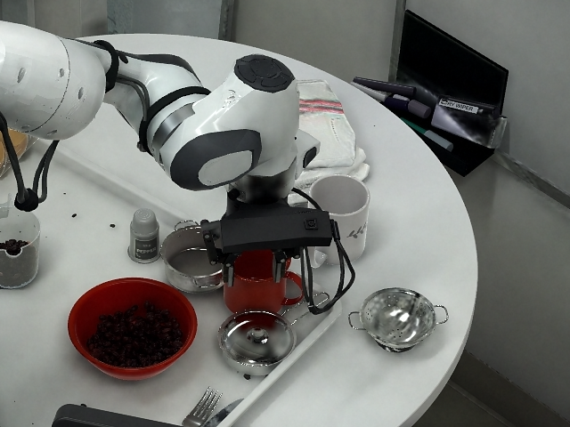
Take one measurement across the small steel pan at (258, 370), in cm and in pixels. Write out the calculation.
Real size: about 10.0 cm
Edge pixels: (220, 347), (296, 336)
Size in pixels = sqrt((296 - 220)^2 + (347 - 336)^2) = 77 px
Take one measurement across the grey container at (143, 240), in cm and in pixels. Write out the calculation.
Real size: about 3.9 cm
Edge pixels: (130, 236), (159, 236)
Size in pixels = 159 - 130 = 29 px
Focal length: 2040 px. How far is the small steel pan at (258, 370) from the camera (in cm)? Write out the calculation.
Distance = focal length * real size / size in pixels = 2040 * 10.0 / 77 = 264.9 cm
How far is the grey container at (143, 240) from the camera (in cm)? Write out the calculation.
Distance = focal length * real size / size in pixels = 2040 * 3.9 / 29 = 274.3 cm
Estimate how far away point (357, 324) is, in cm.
268.4
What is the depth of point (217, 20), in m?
3.50
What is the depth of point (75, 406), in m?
1.78
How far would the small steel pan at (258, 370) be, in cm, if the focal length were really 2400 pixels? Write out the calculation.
Distance = focal length * real size / size in pixels = 2400 * 10.0 / 77 = 311.7 cm
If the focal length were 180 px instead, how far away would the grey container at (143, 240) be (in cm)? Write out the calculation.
Distance = focal length * real size / size in pixels = 180 * 3.9 / 29 = 24.2 cm
